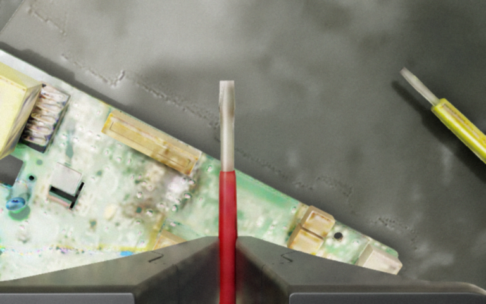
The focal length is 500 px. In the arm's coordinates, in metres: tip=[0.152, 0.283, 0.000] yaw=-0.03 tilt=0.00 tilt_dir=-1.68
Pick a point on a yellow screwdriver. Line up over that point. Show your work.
Yellow screwdriver: at (449, 116)
Where the gripper would land: (235, 185)
Offset right in the image ≈ 0.074 m
Offset up in the image ≈ 0.028 m
Image right, in the arm's axes = (cos(yaw), sin(yaw)) = (cos(-0.03), sin(-0.03)) = (1.000, -0.030)
Image up, in the arm's axes = (-sin(yaw), cos(yaw)) = (0.030, 1.000)
Move = offset right * image right + offset up * image up = 0.074 * (1.000, -0.030) + 0.028 * (0.030, 1.000) = (0.075, 0.026) m
Target = tip + move = (0.152, 0.283) + (0.075, 0.026) = (0.227, 0.309) m
Distance to move = sqrt(0.075^2 + 0.026^2) = 0.079 m
Lined up before the move (within 0.02 m)? 0.079 >= 0.02, so no
